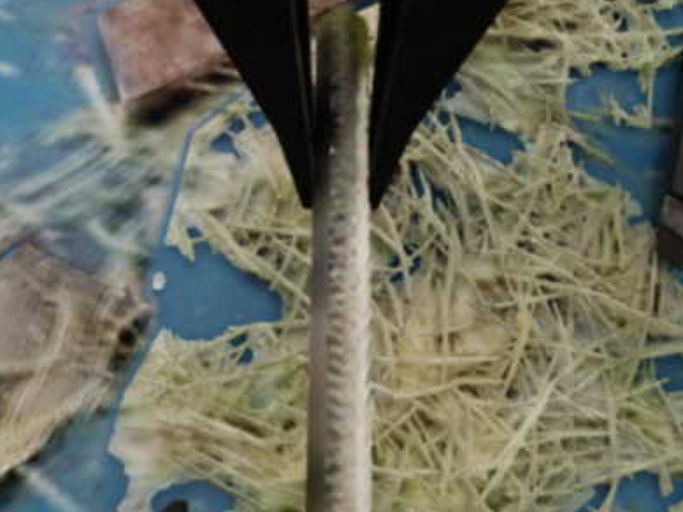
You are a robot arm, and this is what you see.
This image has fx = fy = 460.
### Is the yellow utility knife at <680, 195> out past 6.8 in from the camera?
yes

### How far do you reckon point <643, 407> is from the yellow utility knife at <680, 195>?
4.4 in

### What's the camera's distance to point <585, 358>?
9.2 in

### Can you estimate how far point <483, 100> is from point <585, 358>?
5.8 in

